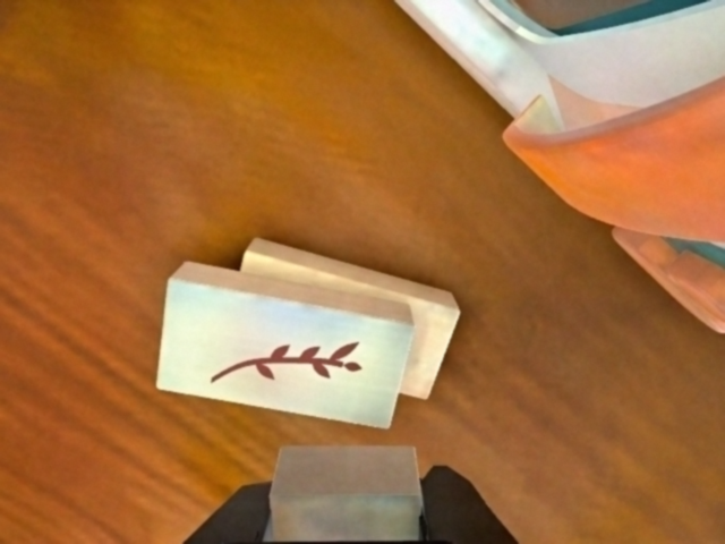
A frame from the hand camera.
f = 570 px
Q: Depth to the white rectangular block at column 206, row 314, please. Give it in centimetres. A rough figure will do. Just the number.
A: 14
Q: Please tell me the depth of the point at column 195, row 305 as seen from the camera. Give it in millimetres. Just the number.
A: 139
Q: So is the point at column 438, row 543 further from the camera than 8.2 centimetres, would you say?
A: No
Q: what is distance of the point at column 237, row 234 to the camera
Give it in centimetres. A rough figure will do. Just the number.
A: 16
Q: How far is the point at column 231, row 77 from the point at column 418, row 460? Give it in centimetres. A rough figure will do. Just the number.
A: 13
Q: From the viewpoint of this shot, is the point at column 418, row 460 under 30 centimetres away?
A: Yes
